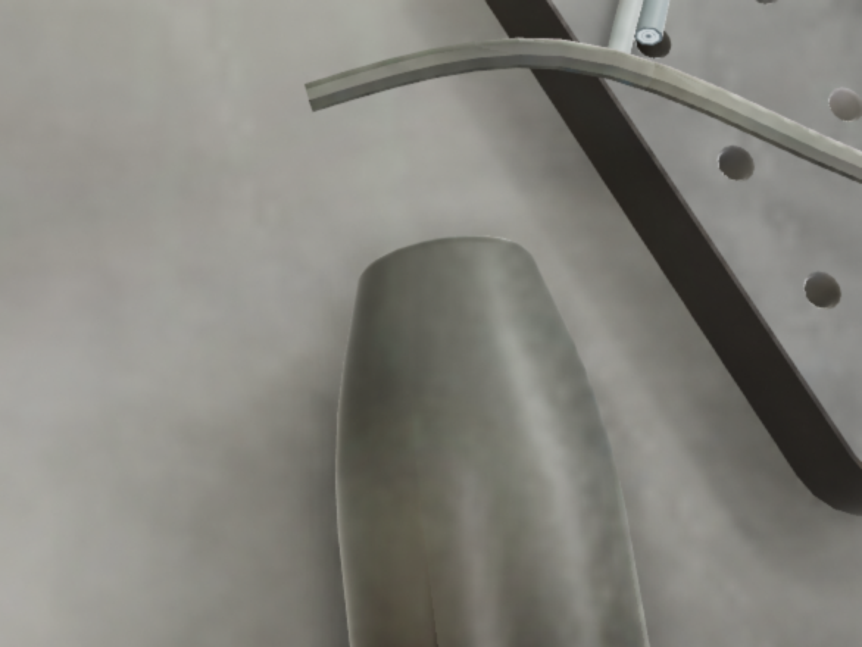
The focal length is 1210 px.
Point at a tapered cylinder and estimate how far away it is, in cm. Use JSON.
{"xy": [489, 600], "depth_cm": 14.4}
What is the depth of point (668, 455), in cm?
20.4
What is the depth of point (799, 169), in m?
0.205
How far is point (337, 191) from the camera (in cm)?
20.8
